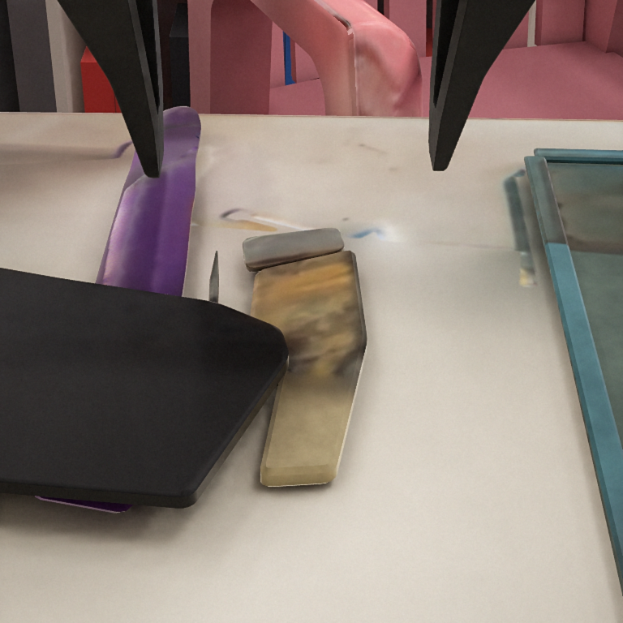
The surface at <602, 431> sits 286 millimetres from the camera.
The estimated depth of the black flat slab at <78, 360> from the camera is 292 millimetres.
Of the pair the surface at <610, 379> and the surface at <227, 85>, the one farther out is the surface at <227, 85>.
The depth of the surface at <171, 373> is 288 millimetres.
